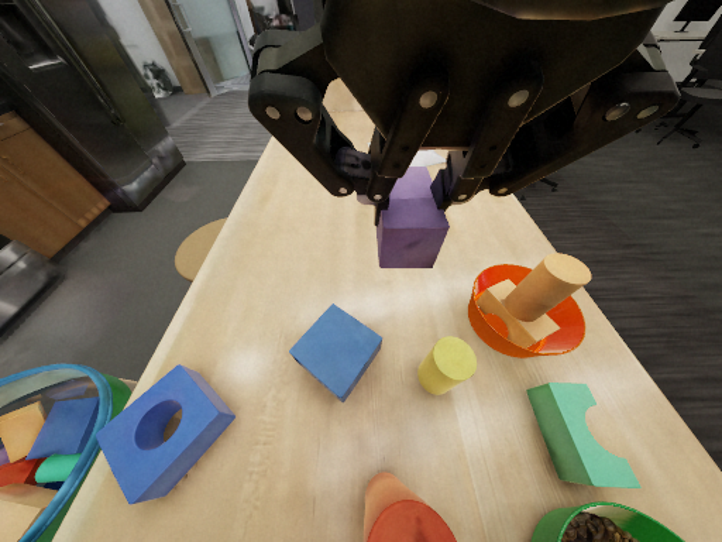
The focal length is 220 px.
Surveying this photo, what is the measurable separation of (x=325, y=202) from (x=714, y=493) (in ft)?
1.926

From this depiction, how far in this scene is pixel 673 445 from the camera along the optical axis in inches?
8.66

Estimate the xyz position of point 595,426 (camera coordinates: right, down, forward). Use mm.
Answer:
(243, 161, 229)

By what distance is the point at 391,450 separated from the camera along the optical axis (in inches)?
8.61

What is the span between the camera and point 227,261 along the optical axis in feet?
1.213

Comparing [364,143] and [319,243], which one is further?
[364,143]

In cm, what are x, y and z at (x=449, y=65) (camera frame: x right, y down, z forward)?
(2.4, -5.5, 6.0)

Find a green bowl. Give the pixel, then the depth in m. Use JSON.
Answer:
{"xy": [650, 532], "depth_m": 0.161}

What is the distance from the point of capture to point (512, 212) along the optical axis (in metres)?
0.443

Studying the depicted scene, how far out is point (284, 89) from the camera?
0.215 ft

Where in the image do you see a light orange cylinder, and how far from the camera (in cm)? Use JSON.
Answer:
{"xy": [537, 297], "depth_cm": 22.4}

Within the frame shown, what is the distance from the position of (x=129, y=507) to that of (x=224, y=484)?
8.1 cm

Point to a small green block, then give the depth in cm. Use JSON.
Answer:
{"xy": [588, 463], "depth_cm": 18.3}

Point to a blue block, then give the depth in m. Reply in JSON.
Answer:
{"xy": [127, 441], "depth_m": 0.195}

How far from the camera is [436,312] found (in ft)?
1.017

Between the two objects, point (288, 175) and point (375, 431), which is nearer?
point (375, 431)

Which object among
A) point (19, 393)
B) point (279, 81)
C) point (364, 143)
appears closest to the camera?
point (279, 81)

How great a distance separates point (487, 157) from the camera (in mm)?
85

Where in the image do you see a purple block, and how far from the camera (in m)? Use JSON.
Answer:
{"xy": [411, 236], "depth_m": 0.131}

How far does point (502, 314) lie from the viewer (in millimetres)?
275

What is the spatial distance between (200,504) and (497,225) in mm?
545

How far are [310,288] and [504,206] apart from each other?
419mm

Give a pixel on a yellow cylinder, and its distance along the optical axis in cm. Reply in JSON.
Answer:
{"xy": [440, 369], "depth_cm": 19.4}
